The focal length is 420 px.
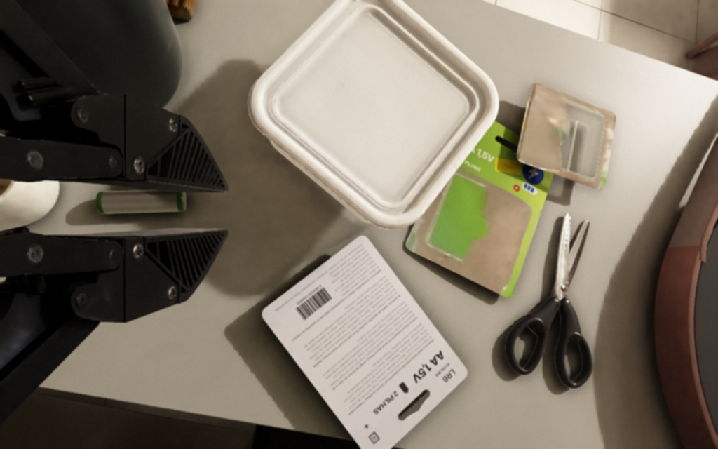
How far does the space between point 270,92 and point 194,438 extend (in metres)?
1.22

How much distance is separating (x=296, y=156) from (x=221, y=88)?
0.10 meters

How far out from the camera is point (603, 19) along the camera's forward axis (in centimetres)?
168.9

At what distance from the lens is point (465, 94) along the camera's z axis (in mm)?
273

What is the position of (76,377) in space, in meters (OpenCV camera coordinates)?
(-0.167, 0.090, 0.251)

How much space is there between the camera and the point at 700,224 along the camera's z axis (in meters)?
0.32

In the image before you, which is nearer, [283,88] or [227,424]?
[283,88]

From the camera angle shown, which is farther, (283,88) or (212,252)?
(283,88)

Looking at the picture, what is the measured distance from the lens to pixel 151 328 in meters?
0.26

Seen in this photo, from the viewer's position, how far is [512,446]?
0.964ft

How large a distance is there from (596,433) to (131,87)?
0.38 metres

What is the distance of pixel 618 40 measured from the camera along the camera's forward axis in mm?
1688

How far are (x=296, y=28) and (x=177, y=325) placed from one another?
223 mm

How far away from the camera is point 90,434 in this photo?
1.13 meters

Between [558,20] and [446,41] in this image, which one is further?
[558,20]

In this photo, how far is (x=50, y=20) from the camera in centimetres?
17.0

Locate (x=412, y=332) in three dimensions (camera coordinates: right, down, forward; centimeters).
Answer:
(3.5, 7.1, 27.7)
